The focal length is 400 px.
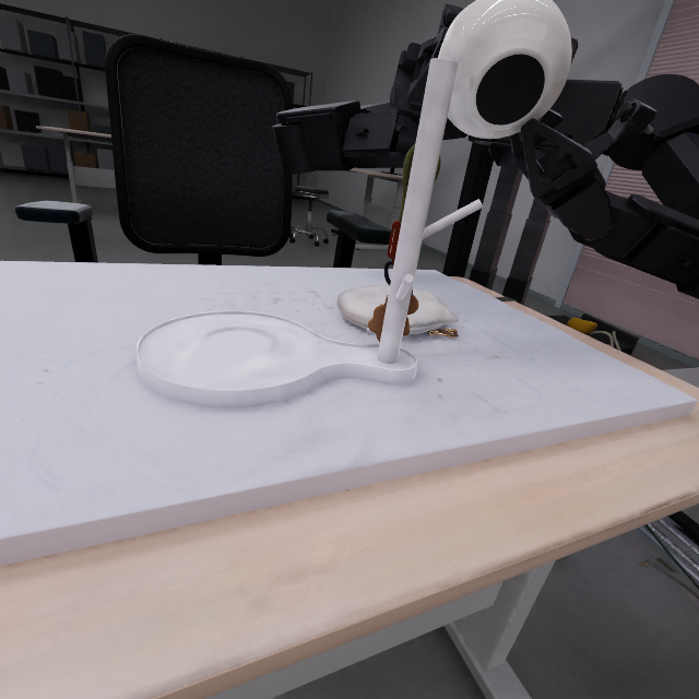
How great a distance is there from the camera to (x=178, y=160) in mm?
1116

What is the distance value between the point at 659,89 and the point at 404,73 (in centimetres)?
51.5

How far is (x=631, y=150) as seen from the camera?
0.74 meters

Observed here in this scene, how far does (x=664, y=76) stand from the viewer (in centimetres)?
71.0

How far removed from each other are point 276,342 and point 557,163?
37.4 centimetres

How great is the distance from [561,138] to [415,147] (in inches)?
9.00

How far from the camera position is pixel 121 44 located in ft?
3.18

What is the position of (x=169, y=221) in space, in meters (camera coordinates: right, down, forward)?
(-0.512, -0.366, 1.149)

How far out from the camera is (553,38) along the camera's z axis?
38.2cm

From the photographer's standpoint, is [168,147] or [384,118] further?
[168,147]

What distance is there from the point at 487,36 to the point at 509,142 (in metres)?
0.51

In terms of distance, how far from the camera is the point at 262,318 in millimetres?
448

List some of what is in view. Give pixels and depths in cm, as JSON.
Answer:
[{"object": "office chair", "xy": [161, 97], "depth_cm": 106.2}, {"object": "white peg stand", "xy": [197, 345], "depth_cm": 36.9}]

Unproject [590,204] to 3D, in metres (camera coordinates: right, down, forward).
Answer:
(0.302, -0.181, 0.506)

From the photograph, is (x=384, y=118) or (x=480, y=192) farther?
(x=480, y=192)

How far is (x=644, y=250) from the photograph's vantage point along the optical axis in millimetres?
552

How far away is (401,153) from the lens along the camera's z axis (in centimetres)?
65.3

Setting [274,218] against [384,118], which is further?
[274,218]
